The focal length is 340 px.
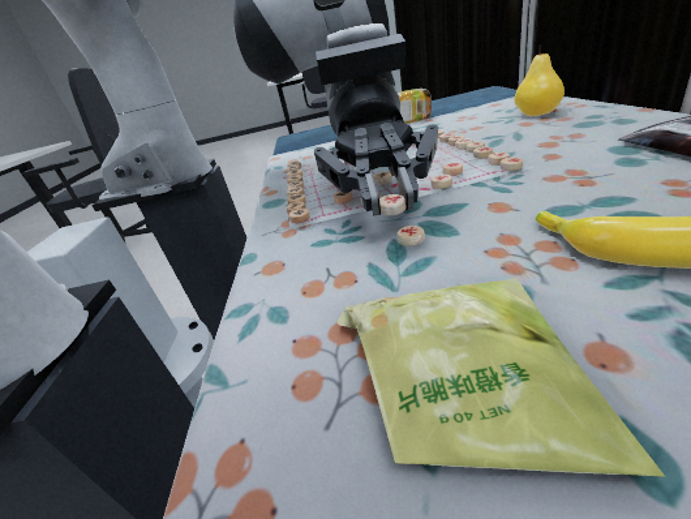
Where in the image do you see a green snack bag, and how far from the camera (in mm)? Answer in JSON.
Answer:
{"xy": [467, 346], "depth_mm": 177}

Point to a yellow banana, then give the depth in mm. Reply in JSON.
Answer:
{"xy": [646, 243], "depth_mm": 226}

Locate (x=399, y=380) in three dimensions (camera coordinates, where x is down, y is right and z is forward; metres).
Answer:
(0.061, 0.027, 0.174)

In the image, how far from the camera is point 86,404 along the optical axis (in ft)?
0.916

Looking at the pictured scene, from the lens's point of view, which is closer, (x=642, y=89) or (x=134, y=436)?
(x=134, y=436)

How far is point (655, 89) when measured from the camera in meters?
0.576

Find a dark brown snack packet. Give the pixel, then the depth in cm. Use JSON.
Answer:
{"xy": [678, 137], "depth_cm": 37.2}

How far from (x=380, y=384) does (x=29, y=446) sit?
26.4 cm

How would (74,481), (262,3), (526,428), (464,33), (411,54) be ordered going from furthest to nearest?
(411,54), (464,33), (262,3), (74,481), (526,428)

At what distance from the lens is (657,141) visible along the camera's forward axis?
0.384 metres

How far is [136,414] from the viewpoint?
0.335 metres

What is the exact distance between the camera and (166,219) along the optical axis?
68.0 centimetres

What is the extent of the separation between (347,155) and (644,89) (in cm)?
58.4

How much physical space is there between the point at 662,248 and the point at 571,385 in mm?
134

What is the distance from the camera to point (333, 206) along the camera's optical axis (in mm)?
429

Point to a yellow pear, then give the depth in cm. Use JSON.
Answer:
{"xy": [541, 76], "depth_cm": 56.4}

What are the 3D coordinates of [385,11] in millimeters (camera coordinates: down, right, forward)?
(-291, 46, 400)

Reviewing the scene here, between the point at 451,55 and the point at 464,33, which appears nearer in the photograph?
the point at 464,33

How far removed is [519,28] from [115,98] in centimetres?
98.9

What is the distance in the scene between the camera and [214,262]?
0.742 meters

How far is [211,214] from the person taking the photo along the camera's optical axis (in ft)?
2.249
